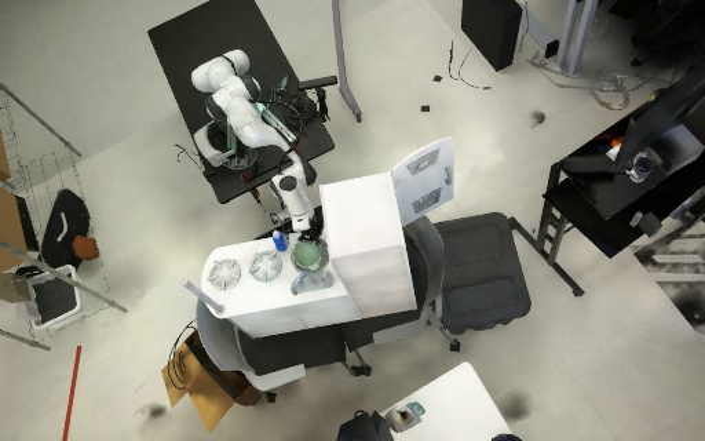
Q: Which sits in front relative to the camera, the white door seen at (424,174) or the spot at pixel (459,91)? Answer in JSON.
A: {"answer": "white door seen at (424,174)"}
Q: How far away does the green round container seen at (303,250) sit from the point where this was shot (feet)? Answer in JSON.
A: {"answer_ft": 8.0}
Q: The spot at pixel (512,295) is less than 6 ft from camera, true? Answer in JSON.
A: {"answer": false}
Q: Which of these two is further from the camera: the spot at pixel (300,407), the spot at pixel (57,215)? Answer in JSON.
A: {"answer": "spot at pixel (57,215)"}
